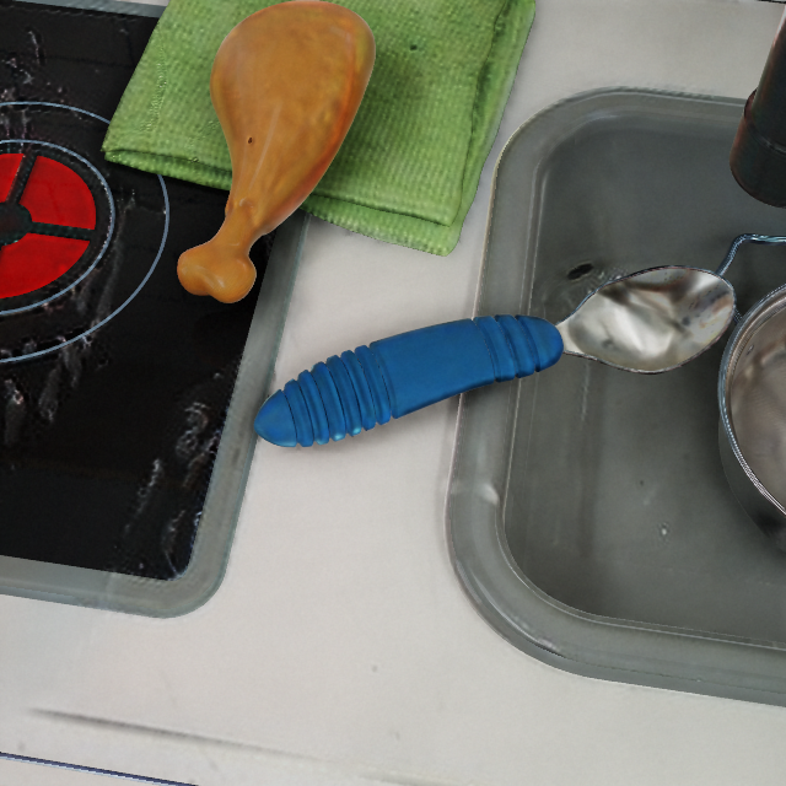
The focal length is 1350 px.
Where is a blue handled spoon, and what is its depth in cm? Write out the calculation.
Pixel: (687, 313)
Edge pixels: (254, 425), (736, 299)
Size in the image = sqrt((736 - 254)^2 + (425 - 299)^2) = 498 px
Actual size: about 13.4 cm
Depth = focal length * actual size / size in the image = 1350 * 13.4 / 498 = 36.3 cm
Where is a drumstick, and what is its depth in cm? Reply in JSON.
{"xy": [283, 79], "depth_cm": 35.4}
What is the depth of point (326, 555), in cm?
32.9
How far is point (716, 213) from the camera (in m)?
0.423
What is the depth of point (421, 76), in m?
0.402
